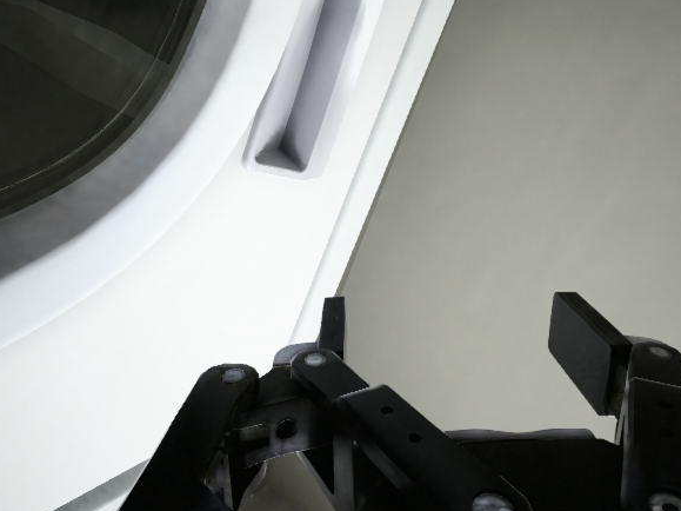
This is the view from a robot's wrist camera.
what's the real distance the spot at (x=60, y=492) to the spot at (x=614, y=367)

9.0in.

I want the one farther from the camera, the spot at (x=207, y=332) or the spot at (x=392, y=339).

The spot at (x=392, y=339).

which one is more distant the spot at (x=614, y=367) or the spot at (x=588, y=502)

The spot at (x=614, y=367).

